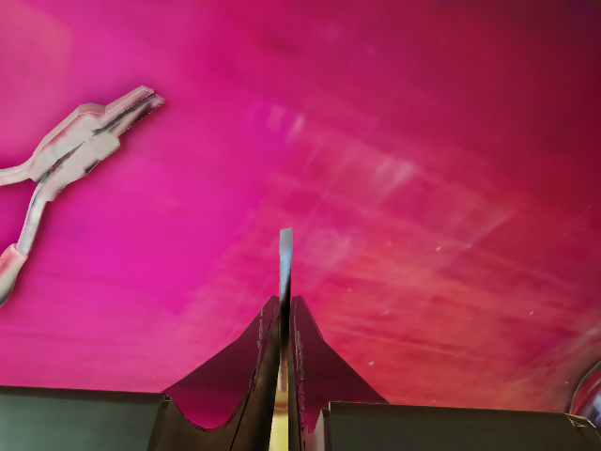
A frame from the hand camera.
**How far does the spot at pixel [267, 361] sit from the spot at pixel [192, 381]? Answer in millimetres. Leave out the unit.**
24

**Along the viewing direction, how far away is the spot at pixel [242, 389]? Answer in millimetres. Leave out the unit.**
86

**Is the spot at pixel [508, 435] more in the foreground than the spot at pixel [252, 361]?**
Yes

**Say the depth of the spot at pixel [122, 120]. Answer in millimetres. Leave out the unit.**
184

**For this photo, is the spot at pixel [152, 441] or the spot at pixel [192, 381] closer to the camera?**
spot at pixel [152, 441]

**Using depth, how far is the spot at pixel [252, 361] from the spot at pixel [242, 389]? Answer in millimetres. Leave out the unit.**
13

